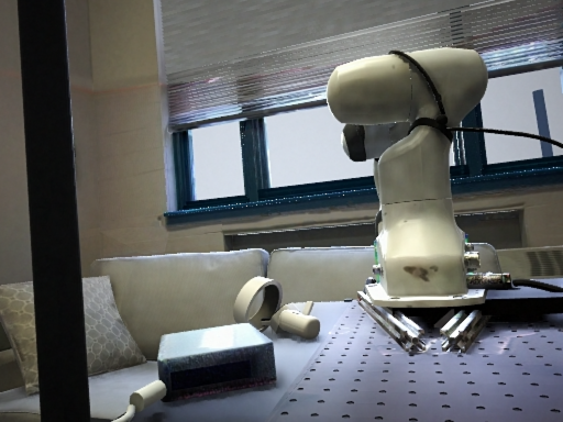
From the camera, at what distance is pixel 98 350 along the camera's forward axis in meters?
1.548

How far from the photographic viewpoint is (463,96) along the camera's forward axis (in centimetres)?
62.0

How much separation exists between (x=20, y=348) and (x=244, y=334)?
133.8 cm

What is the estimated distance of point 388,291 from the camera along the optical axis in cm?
55.5

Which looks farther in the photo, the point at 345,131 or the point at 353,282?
the point at 353,282

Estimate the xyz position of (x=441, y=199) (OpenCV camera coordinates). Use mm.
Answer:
(242, -17, 613)

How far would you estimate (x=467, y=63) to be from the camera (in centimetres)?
61.6

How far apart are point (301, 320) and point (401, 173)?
26.8 centimetres

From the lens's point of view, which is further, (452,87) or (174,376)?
(452,87)

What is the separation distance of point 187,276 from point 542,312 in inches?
61.21

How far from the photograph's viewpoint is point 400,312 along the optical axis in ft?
1.825

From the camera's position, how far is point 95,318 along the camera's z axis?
1637 mm

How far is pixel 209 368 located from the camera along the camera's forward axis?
406 mm

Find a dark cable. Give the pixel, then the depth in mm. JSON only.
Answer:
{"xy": [516, 284], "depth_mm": 540}

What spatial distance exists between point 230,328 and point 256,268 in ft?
4.272

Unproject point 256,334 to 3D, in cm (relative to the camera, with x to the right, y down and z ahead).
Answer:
(-2.8, 14.2, 46.6)

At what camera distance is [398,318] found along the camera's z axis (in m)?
0.541

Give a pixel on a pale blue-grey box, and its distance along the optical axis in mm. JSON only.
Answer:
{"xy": [230, 355], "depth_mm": 413}

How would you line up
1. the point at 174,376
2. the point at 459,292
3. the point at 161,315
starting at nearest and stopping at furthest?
the point at 174,376 < the point at 459,292 < the point at 161,315
